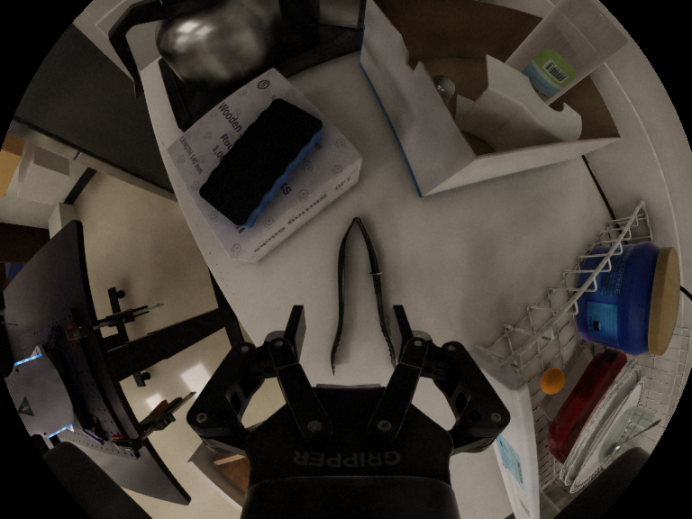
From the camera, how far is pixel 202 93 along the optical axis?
249 millimetres

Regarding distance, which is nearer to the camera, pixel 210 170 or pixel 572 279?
pixel 210 170

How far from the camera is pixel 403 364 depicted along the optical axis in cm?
10.8

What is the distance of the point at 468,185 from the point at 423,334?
0.215 meters

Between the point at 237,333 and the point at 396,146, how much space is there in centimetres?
102.9

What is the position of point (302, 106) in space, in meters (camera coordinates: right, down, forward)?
(-0.040, -0.141, 0.199)

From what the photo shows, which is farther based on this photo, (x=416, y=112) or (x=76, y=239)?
(x=76, y=239)

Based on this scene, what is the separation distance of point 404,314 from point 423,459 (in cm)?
9.7

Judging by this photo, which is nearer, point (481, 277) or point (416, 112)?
point (416, 112)

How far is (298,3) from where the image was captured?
0.708ft

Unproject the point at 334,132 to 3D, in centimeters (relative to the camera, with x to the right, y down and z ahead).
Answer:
(-1.0, -11.2, 19.9)

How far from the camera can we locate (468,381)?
9.8 cm

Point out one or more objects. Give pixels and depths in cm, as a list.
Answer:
- steel coffee carafe (217,49): 17.4 cm
- foam block (257,152): 17.4 cm
- orange ball (550,385): 23.3 cm
- white dish rack (515,445): 15.3 cm

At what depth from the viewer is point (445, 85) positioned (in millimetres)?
176

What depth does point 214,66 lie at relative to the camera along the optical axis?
197mm

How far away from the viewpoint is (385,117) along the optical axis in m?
0.269

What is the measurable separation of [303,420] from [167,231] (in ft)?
4.596

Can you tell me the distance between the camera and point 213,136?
195 millimetres
